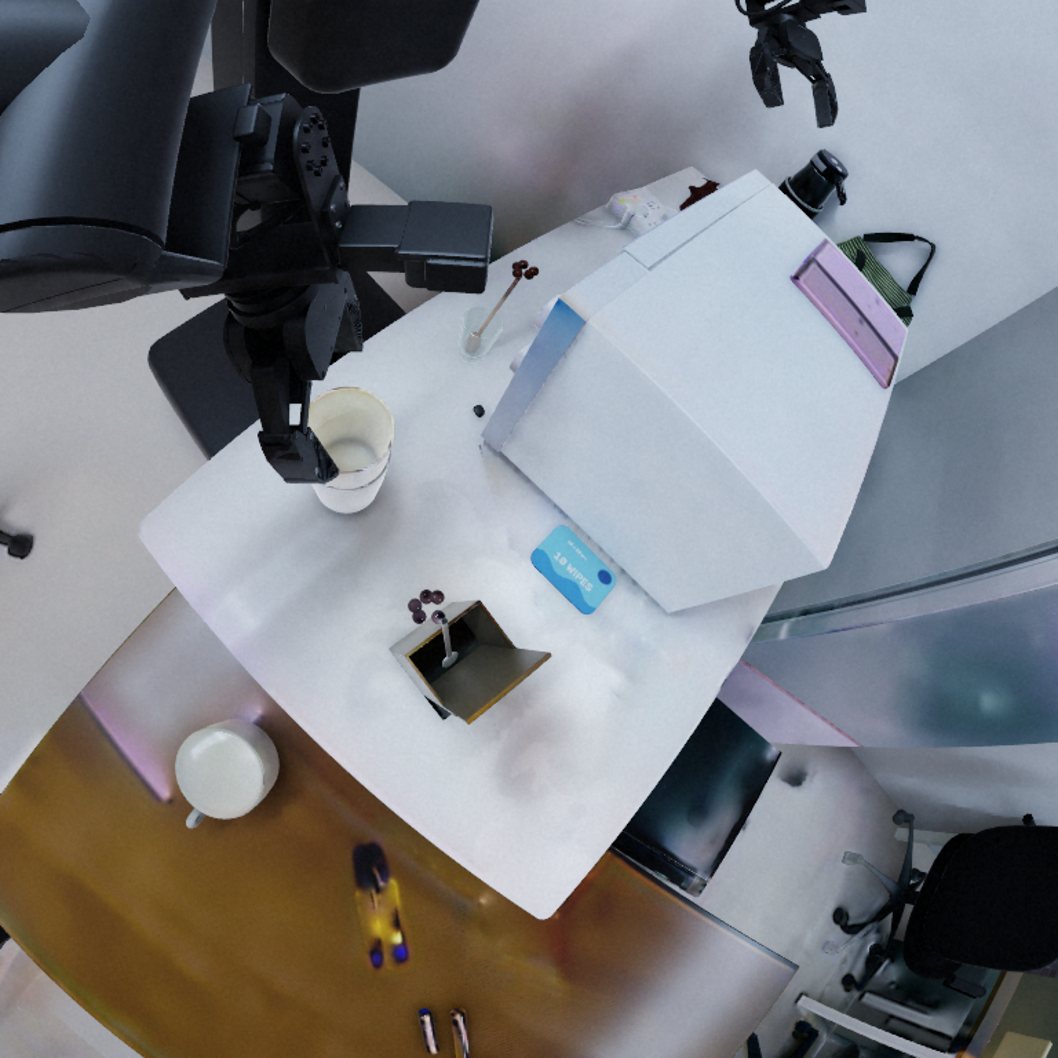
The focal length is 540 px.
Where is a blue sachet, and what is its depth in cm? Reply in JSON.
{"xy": [586, 587], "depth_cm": 58.9}
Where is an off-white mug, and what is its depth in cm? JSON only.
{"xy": [266, 743], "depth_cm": 43.9}
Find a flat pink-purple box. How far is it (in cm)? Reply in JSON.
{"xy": [832, 276], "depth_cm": 50.7}
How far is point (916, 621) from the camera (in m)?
0.553
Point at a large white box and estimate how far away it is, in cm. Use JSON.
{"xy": [610, 413], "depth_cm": 43.0}
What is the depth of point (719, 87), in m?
0.770
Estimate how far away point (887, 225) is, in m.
0.759
